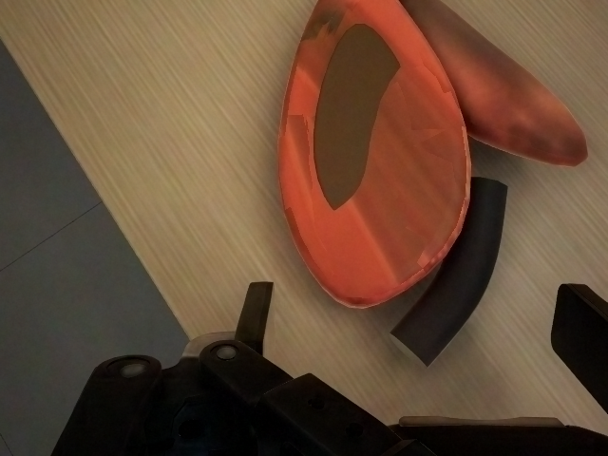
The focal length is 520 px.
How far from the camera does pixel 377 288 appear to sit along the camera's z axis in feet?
0.556

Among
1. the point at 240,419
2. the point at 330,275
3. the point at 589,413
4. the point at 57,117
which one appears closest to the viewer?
the point at 240,419

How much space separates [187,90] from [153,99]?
16 mm

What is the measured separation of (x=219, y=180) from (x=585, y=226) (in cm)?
15.4

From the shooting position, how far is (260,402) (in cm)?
9.0

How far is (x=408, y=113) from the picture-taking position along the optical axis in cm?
18.4

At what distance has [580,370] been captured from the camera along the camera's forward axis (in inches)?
5.51

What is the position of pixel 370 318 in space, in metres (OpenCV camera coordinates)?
(0.026, 0.036, 0.207)

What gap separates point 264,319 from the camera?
0.130 meters

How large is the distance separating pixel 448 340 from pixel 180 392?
97mm

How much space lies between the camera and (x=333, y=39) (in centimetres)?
19.6

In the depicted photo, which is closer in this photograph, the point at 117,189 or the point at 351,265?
the point at 351,265

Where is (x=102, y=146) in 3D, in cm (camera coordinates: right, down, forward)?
(-8.8, -3.5, 22.5)

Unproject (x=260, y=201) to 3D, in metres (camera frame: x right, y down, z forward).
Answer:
(-0.018, -0.011, 0.218)

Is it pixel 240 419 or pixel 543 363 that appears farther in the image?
pixel 543 363

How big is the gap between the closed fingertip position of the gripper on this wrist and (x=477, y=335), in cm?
5.5

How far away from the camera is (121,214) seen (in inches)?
8.57

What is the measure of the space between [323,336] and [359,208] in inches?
2.28

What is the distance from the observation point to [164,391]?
10.7 cm

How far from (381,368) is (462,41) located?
0.128 meters

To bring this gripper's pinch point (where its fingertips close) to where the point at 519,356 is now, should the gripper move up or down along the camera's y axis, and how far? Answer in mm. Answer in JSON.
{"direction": "down", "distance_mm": 29}

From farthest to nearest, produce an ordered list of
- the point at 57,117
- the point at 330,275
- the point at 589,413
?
1. the point at 57,117
2. the point at 589,413
3. the point at 330,275

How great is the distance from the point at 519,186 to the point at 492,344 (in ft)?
0.220

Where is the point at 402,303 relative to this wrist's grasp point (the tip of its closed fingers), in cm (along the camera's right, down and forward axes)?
(0.6, 0.9, 3.9)

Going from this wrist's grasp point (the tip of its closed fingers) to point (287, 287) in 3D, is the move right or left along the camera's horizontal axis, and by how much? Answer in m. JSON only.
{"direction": "left", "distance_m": 0.040}

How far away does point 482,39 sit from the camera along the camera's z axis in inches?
7.71

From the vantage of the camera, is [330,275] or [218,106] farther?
[218,106]
